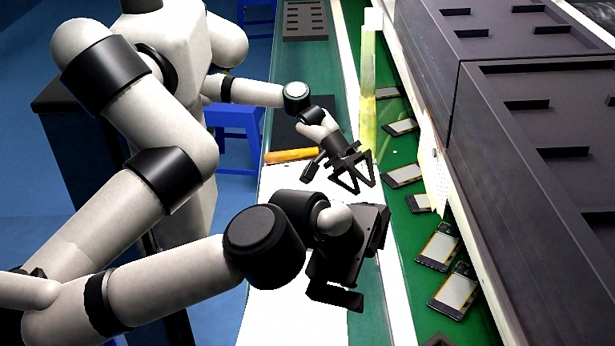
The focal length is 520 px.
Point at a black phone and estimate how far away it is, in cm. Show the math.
Pixel: (444, 238)
Edge pixels: (428, 239), (456, 256)
Span in pixels = √((456 - 428)² + (256 - 239)²) = 33 px
Actual span ≈ 7.8 cm
Distance = focal length × actual span / span in pixels = 520 × 7.8 / 33 = 122.9 cm
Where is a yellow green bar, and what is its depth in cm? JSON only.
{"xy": [368, 136], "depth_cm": 143.2}
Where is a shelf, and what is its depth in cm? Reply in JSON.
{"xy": [494, 292], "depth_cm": 55.0}
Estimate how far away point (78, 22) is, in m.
0.621
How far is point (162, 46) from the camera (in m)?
0.683
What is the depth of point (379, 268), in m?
1.155
